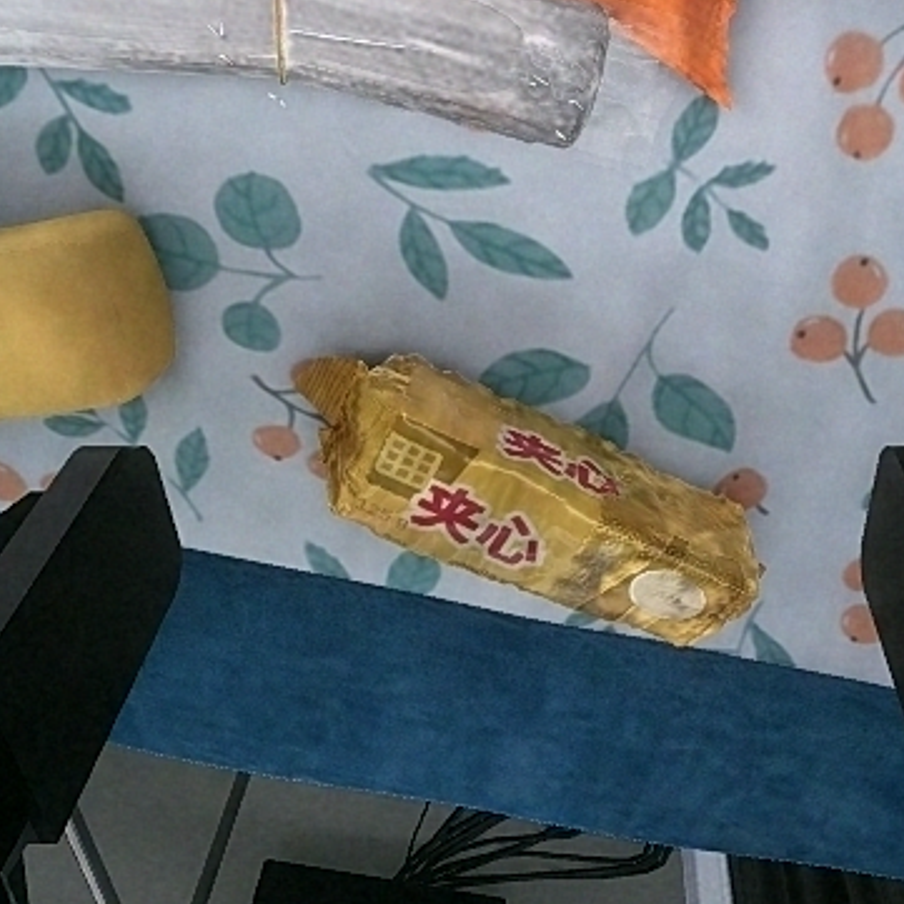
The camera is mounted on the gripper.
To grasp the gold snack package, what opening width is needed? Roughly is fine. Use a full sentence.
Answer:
The true width of the gold snack package is 0.07 m.
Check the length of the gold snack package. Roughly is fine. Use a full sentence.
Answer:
Lengthwise, the gold snack package comes in at around 0.18 m.
